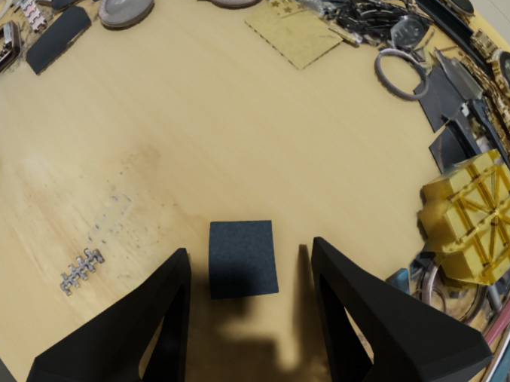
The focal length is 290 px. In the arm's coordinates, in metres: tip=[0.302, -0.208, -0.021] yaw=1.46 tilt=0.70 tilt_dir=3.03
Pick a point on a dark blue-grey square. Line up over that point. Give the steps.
Dark blue-grey square: at (229, 245)
Spot straight below the gripper: (249, 253)
Gap right in the image ~ -0.009 m
Gap up in the image ~ 0.004 m
Image right, in the arm's axes = (cos(yaw), sin(yaw)) = (cos(1.46), sin(1.46)) = (0.111, 0.994)
Image up, in the arm's axes = (-sin(yaw), cos(yaw)) = (-0.994, 0.111)
Move = gap right * image right + gap up * image up = -0.009 * (0.111, 0.994) + 0.004 * (-0.994, 0.111) = (-0.005, -0.009) m
Target = tip + move = (0.302, -0.208) + (-0.005, -0.009) = (0.297, -0.217) m
Length of the move = sqrt((-0.005)**2 + (-0.009)**2) = 0.010 m
Lined up to begin with (within 0.02 m)? 0.010 < 0.02, so yes
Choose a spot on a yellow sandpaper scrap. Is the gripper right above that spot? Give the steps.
Yellow sandpaper scrap: at (294, 23)
Spot straight below the gripper: (249, 253)
Gap right in the image ~ 0.030 m
Gap up in the image ~ 0.124 m
Image right, in the arm's axes = (cos(yaw), sin(yaw)) = (cos(1.46), sin(1.46)) = (0.111, 0.994)
Image up, in the arm's axes = (-sin(yaw), cos(yaw)) = (-0.994, 0.111)
Move = gap right * image right + gap up * image up = 0.030 * (0.111, 0.994) + 0.124 * (-0.994, 0.111) = (-0.120, 0.044) m
Target = tip + move = (0.302, -0.208) + (-0.120, 0.044) = (0.182, -0.164) m
Length of the move = sqrt((-0.120)**2 + 0.044**2) = 0.128 m
Lined up (within 0.02 m)? 0.128 >= 0.02, so no
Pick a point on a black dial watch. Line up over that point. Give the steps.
Black dial watch: at (456, 4)
Spot straight below the gripper: (249, 253)
Gap right in the image ~ 0.164 m
Gap up in the image ~ 0.162 m
Image right, in the arm's axes = (cos(yaw), sin(yaw)) = (cos(1.46), sin(1.46)) = (0.111, 0.994)
Image up, in the arm's axes = (-sin(yaw), cos(yaw)) = (-0.994, 0.111)
Move = gap right * image right + gap up * image up = 0.164 * (0.111, 0.994) + 0.162 * (-0.994, 0.111) = (-0.143, 0.181) m
Target = tip + move = (0.302, -0.208) + (-0.143, 0.181) = (0.159, -0.027) m
Length of the move = sqrt((-0.143)**2 + 0.181**2) = 0.231 m
Lined up to begin with (within 0.02 m)? 0.231 >= 0.02, so no
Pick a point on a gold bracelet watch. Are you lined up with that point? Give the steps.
Gold bracelet watch: at (497, 68)
Spot straight below the gripper: (249, 253)
Gap right in the image ~ 0.169 m
Gap up in the image ~ 0.100 m
Image right, in the arm's axes = (cos(yaw), sin(yaw)) = (cos(1.46), sin(1.46)) = (0.111, 0.994)
Image up, in the arm's axes = (-sin(yaw), cos(yaw)) = (-0.994, 0.111)
Move = gap right * image right + gap up * image up = 0.169 * (0.111, 0.994) + 0.100 * (-0.994, 0.111) = (-0.081, 0.179) m
Target = tip + move = (0.302, -0.208) + (-0.081, 0.179) = (0.221, -0.029) m
Length of the move = sqrt((-0.081)**2 + 0.179**2) = 0.196 m
Lined up (within 0.02 m)? 0.196 >= 0.02, so no
